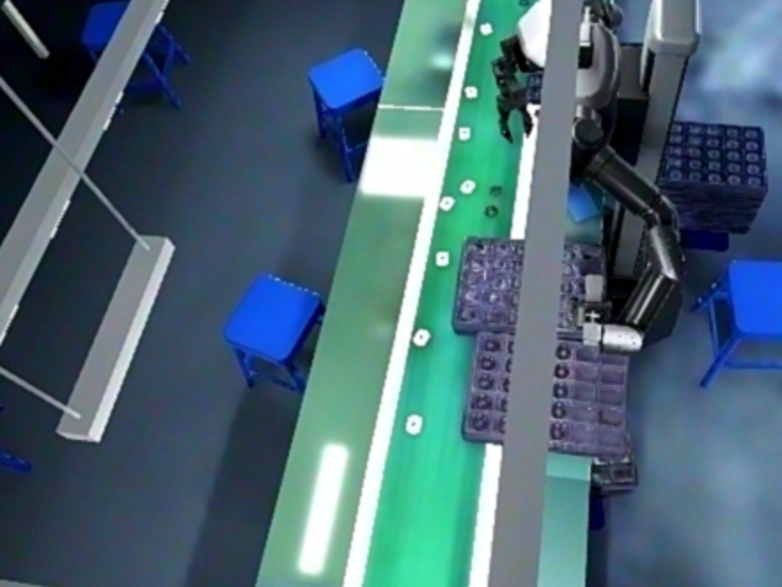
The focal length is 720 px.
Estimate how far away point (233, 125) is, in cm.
365.3
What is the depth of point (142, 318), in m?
1.37
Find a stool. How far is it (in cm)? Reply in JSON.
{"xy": [779, 316], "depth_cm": 241.4}
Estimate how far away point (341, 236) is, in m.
3.25
